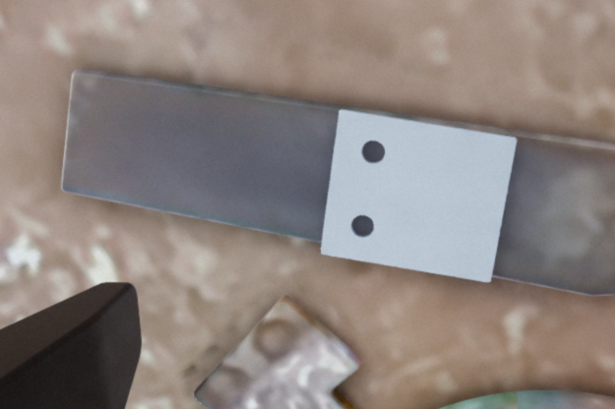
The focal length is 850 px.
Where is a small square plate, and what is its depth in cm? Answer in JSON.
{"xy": [439, 208], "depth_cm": 20.5}
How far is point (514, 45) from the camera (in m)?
0.202
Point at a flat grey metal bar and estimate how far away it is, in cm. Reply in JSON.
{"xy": [177, 146], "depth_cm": 20.9}
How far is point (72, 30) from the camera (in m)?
0.209
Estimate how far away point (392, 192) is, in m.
0.205
